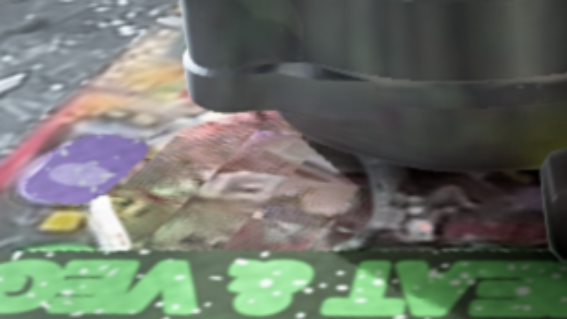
I want the one farther from the camera, the spot at 161,56 or the spot at 252,249. Answer: The spot at 161,56, I'd say.
Tell me the distance from the camera to the spot at 39,288. Answer: Looks like 14.9 inches.
How far is the spot at 274,87 from me, looking through this camera? Answer: I'd say 15.2 inches.
How far away from the viewer does the spot at 351,94 sit? Answer: Somewhere near 15.0 inches.
How far from the camera would you say the spot at 398,94 is? Answer: About 14.8 inches from the camera.
